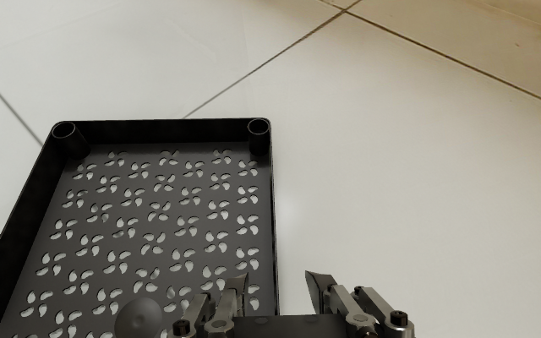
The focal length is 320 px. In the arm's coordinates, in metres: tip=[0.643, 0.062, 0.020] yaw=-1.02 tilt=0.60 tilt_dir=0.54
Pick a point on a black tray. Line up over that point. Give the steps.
Black tray: at (172, 136)
Going straight down, the gripper lands at: (276, 278)
Offset right in the picture ~ -0.101 m
Offset up in the picture ~ 0.161 m
Picture right, in the arm's axes = (cos(yaw), sin(yaw)) = (cos(-1.02), sin(-1.02)) = (0.523, -0.852)
Picture up, in the arm's axes = (-sin(yaw), cos(yaw)) = (0.852, 0.523)
Move = offset right * picture right + offset up * picture up = -0.101 * (0.523, -0.852) + 0.161 * (0.852, 0.523) = (0.084, 0.170) m
New position = tip + move = (0.643, 0.062) + (0.084, 0.170) = (0.727, 0.232) m
Length of the move = sqrt(0.084**2 + 0.170**2) = 0.190 m
Already lined up (within 0.02 m)? 0.190 >= 0.02, so no
